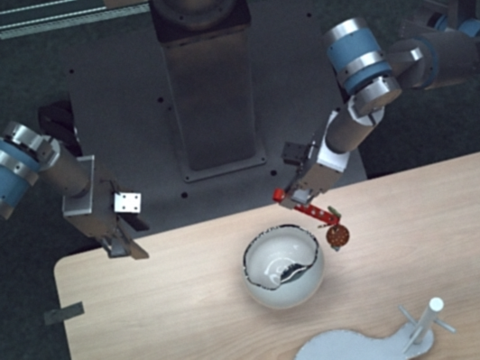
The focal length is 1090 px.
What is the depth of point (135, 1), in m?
1.52
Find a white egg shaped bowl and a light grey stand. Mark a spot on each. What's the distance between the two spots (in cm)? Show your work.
White egg shaped bowl: pixel (290, 275), depth: about 173.7 cm
Light grey stand: pixel (418, 345), depth: about 179.1 cm
Difference across the image: about 24.0 cm
Depth difference = 179.1 - 173.7 = 5.4 cm
Straight-line distance = sqrt(difference across the image^2 + depth difference^2) = sqrt(24.0^2 + 5.4^2) = 24.6 cm
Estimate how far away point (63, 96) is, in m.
2.66
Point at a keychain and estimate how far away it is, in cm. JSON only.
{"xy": [336, 232], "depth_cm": 170.8}
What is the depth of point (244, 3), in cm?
170.7
